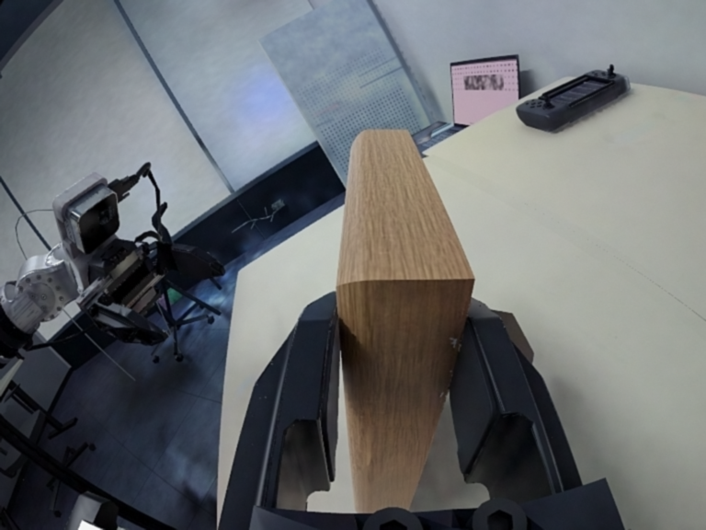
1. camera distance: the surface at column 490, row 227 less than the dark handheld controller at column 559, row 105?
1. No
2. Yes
2
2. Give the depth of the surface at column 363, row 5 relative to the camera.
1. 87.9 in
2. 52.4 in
2
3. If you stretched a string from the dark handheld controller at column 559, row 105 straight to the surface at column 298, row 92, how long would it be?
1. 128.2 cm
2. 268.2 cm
1
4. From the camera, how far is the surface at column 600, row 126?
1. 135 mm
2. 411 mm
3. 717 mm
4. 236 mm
2
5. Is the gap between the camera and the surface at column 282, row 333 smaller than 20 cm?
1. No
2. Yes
1
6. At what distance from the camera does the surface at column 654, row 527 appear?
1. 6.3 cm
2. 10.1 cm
2
